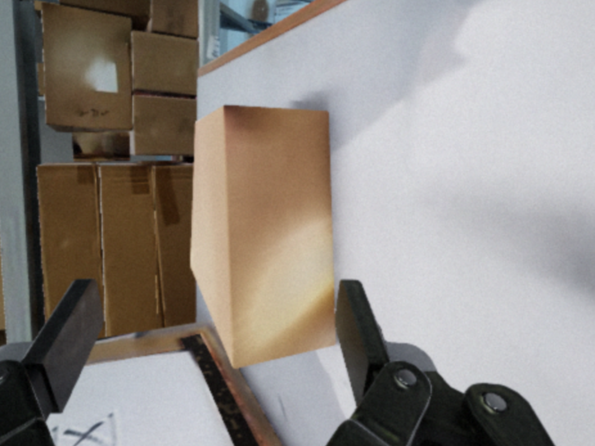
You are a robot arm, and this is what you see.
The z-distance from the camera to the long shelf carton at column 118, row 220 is 92.8 centimeters.
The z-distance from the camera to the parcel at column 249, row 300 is 25.7 centimeters.
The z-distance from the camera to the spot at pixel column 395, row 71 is 22.5 centimeters.
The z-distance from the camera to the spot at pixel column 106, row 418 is 36.8 centimeters.
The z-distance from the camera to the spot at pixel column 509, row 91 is 17.2 centimeters.
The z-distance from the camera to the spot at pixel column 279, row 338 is 27.1 centimeters.
